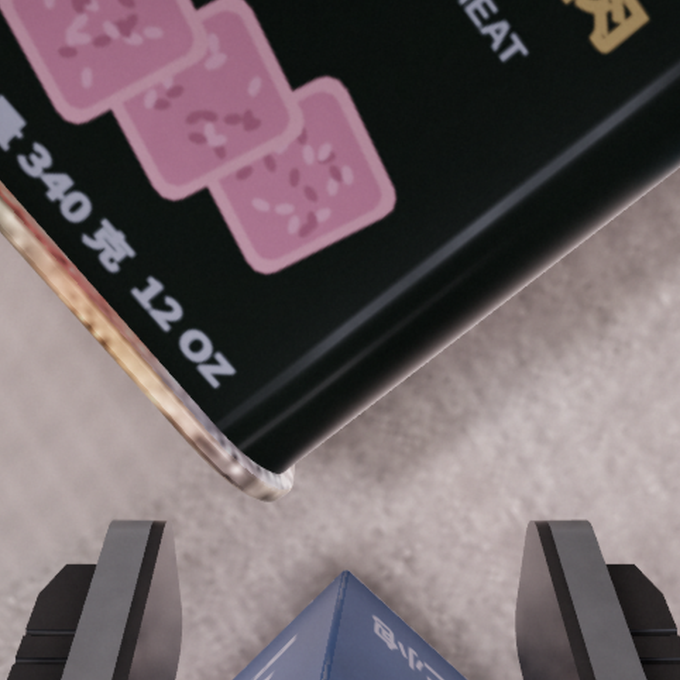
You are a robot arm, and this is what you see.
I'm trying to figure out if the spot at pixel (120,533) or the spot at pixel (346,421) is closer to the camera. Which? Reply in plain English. In the comparison between the spot at pixel (120,533) and the spot at pixel (346,421), the closer to the camera is the spot at pixel (120,533).
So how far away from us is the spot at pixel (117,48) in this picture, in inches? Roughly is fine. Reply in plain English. In this image, the depth of the spot at pixel (117,48) is roughly 5 in.
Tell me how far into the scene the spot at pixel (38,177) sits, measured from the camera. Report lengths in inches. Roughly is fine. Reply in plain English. In camera coordinates, the spot at pixel (38,177) has a depth of 5 in.
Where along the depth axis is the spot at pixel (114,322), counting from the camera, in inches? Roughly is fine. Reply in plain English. From where the picture was taken, the spot at pixel (114,322) is about 5 in away.
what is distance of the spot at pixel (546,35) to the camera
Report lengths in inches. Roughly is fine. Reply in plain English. The spot at pixel (546,35) lies at roughly 5 in from the camera.
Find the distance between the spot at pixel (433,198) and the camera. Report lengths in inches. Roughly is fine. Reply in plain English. The spot at pixel (433,198) appears at a camera distance of 5 in.
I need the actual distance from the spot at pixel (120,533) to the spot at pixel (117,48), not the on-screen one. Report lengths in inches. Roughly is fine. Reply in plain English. The estimated distance from the spot at pixel (117,48) to the spot at pixel (120,533) is 2 in.
